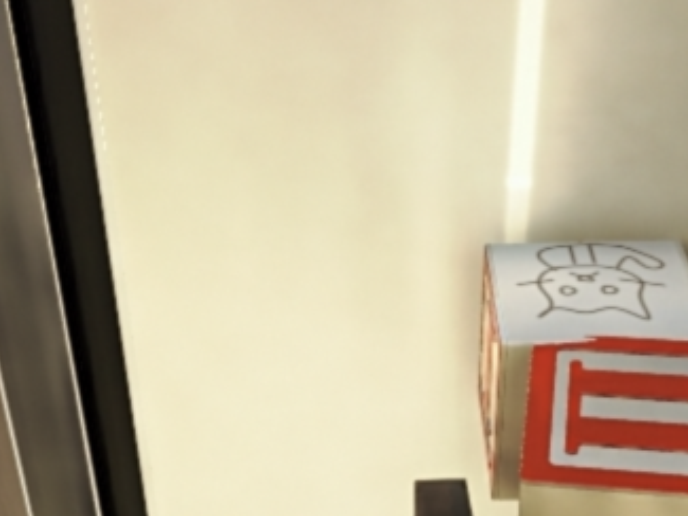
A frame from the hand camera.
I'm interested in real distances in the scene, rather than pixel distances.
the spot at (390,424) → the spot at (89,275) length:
3.4 inches.
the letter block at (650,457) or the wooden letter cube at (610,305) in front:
The letter block.
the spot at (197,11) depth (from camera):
6.8 inches.
